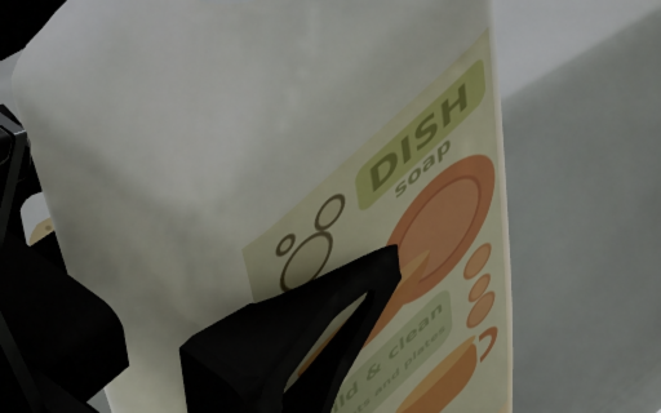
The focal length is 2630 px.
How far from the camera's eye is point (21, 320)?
56.5cm

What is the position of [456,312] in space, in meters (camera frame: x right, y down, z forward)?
(0.031, 0.026, 0.653)

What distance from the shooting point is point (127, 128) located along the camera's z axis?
0.55 metres

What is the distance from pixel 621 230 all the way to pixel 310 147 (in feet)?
1.49

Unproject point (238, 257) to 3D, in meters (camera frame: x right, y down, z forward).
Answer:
(-0.020, 0.011, 0.560)

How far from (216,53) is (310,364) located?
0.10m

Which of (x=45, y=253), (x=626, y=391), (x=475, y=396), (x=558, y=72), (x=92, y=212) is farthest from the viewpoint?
(x=626, y=391)

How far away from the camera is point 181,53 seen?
545 mm

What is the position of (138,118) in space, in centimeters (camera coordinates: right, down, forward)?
(-4.0, -1.8, 54.9)

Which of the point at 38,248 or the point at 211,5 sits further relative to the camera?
the point at 38,248

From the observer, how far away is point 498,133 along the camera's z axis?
0.62m

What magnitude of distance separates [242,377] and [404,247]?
0.247 feet

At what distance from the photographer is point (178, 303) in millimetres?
582

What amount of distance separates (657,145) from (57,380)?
0.46m

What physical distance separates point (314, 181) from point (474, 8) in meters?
0.05

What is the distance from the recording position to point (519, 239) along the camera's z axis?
3.177ft

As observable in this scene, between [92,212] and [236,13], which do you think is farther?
[92,212]

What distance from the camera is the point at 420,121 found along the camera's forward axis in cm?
58.5

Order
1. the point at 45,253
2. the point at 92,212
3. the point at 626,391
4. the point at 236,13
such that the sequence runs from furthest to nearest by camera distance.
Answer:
the point at 626,391, the point at 45,253, the point at 92,212, the point at 236,13

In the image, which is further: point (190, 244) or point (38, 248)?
point (38, 248)

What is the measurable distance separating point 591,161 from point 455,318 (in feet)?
1.06

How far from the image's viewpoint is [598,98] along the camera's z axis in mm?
954

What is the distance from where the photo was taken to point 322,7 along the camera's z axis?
549 millimetres
